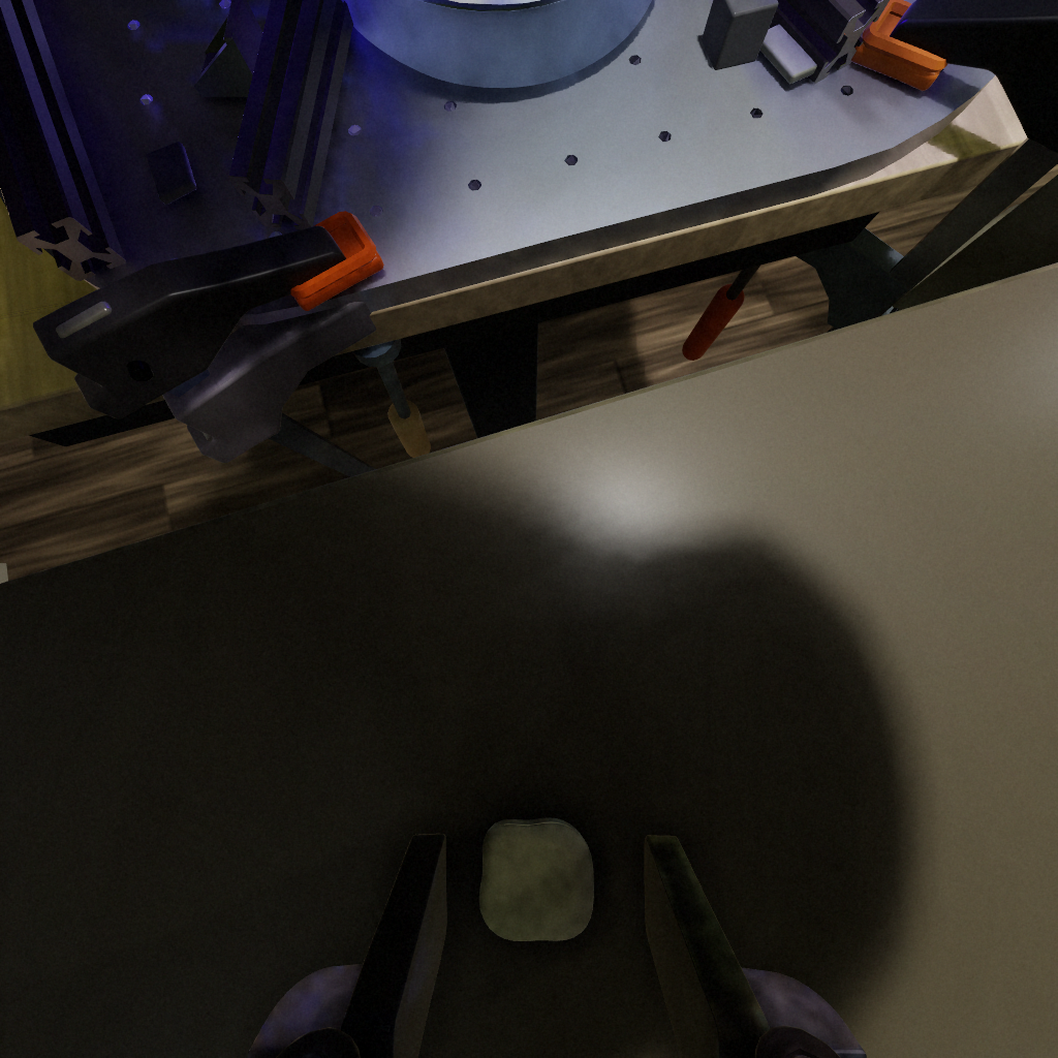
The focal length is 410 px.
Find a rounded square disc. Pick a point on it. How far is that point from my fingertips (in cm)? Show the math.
Where the fingertips would meet: pixel (544, 873), depth ≈ 9.2 cm
Rounded square disc: pixel (520, 906), depth ≈ 9.1 cm
Ahead = object depth - fingertip depth = 9.1 - 9.2 = -0.1 cm
Right of the fingertips ≈ -0.5 cm
Down from the fingertips ≈ 0.5 cm
Straight-line distance = √(ahead² + right² + down²) = √((-0.1)² + (-0.5)² + 0.5²) = 0.7 cm
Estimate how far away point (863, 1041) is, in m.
0.093
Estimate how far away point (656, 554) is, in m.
0.108
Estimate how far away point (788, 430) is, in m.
0.112
